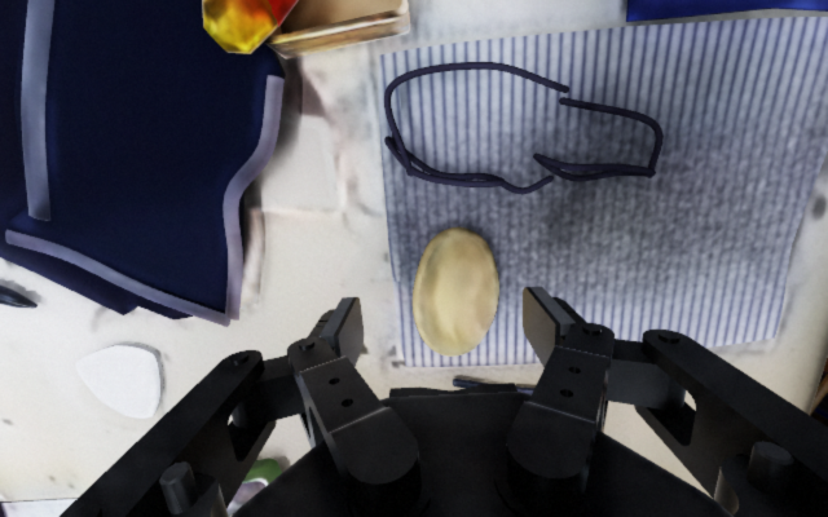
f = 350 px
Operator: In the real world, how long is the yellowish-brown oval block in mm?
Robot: 75 mm.
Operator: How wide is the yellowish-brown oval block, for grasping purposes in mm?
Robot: 47 mm.
